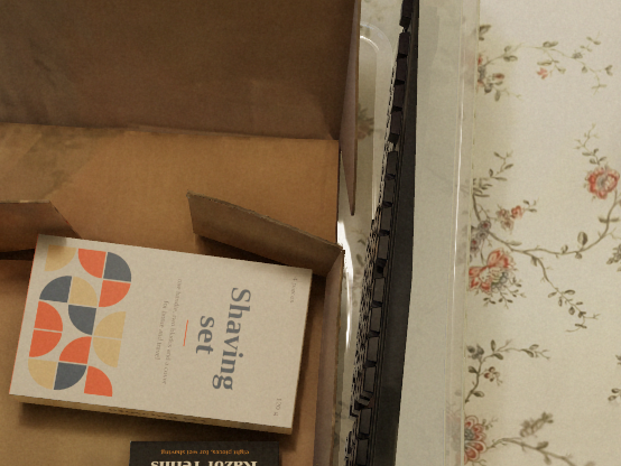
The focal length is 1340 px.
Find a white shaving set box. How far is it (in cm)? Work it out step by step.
Location: (193, 367)
Endpoints: (22, 317), (302, 352)
Span in the image = √((302 − 22)² + (352 − 317)²) = 282 px
Actual span ≈ 18.6 cm
Distance from the camera = focal length × actual span ÷ span in the image = 1340 × 18.6 ÷ 282 = 88.4 cm
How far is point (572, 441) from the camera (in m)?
0.93
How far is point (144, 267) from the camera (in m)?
0.90
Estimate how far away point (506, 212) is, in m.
0.97
